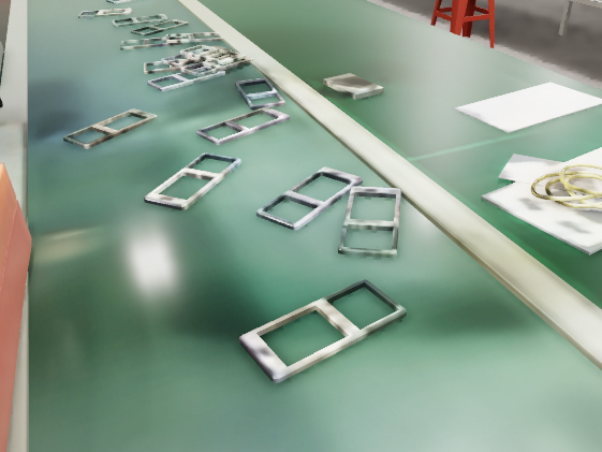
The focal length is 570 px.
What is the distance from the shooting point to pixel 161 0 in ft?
5.15

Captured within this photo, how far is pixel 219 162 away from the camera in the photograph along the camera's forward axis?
698 mm

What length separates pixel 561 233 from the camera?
20.70 inches

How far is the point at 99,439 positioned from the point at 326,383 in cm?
15.3

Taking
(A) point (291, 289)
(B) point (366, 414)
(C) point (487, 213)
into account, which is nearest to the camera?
(B) point (366, 414)

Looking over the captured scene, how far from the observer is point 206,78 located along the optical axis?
3.187ft

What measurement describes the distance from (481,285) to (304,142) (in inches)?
13.39

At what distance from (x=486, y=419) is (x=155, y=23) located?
123.7 centimetres

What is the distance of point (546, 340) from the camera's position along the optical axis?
41.7 cm

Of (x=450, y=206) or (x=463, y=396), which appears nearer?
(x=463, y=396)

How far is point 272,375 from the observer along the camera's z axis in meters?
0.39

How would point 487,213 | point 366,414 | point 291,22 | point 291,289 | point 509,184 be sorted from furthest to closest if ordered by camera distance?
point 291,22 → point 509,184 → point 487,213 → point 291,289 → point 366,414

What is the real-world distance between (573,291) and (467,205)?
0.15 metres

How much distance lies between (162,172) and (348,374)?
385 millimetres

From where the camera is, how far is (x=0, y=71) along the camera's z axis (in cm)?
105.4

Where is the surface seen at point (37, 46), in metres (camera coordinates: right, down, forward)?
(-0.548, -0.370, 1.206)

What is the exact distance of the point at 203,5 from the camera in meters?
1.46

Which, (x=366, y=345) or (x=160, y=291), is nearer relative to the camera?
(x=366, y=345)

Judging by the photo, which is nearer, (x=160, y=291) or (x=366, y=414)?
(x=366, y=414)

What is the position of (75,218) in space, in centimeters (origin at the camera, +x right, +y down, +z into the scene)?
(-23.6, -0.8, 59.8)

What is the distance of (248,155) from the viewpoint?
71.3 cm

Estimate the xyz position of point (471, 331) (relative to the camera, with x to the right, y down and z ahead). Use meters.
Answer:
(0.130, 0.080, 0.429)

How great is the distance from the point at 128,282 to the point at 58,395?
0.422 feet
